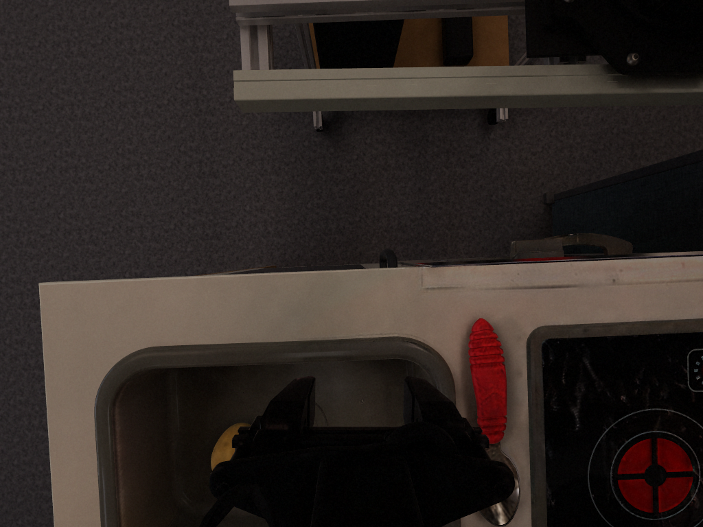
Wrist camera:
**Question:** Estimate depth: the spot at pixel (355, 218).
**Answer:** 864 millimetres.

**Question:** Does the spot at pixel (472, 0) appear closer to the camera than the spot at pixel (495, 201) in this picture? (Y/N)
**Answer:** Y.

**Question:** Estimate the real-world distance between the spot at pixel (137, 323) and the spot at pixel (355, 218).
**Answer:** 675 millimetres.

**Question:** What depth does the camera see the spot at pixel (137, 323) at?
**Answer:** 227 millimetres.

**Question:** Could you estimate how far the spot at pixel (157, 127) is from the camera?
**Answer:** 856 millimetres.

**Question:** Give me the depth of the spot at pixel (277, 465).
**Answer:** 112 millimetres.

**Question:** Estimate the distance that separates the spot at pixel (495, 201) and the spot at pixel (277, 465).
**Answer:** 882 millimetres.

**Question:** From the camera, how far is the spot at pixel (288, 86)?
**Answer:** 221 millimetres.

